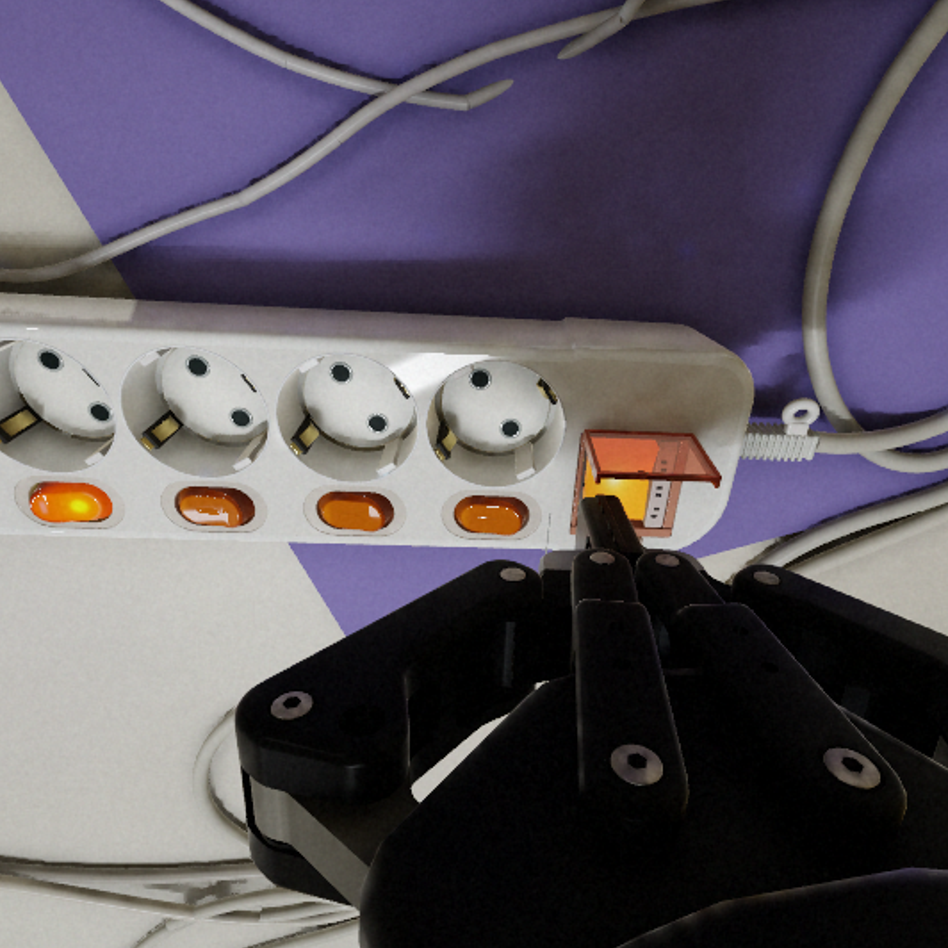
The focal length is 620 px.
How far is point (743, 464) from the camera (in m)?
0.23
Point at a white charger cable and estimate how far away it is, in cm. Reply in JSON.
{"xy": [412, 89], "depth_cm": 16.5}
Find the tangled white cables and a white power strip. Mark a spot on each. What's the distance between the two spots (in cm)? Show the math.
Tangled white cables: pixel (872, 444), depth ≈ 21.5 cm
White power strip: pixel (489, 428), depth ≈ 19.8 cm
Difference in the image plane ≈ 13.1 cm
Depth difference = 21.5 - 19.8 = 1.7 cm
Total distance = sqrt(difference in the image plane^2 + depth difference^2) = sqrt(13.1^2 + 1.7^2) = 13.2 cm
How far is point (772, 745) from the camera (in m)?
0.08
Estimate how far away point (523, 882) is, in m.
0.06
